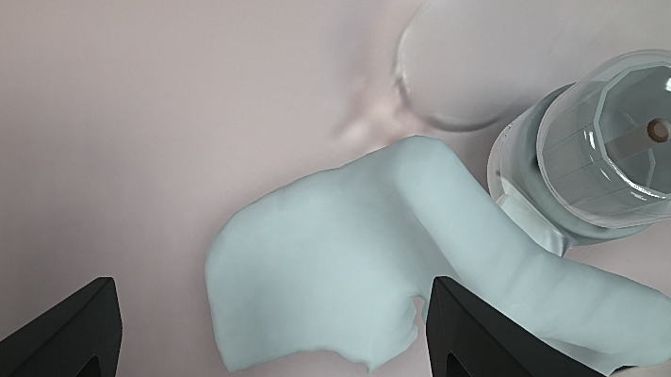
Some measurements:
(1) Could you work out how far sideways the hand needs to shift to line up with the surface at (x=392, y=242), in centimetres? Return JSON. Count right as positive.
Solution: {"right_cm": 3.7}
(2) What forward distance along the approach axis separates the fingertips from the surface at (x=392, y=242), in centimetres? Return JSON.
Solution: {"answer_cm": 7.0}
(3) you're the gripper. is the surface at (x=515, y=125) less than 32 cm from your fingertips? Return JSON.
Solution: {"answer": true}
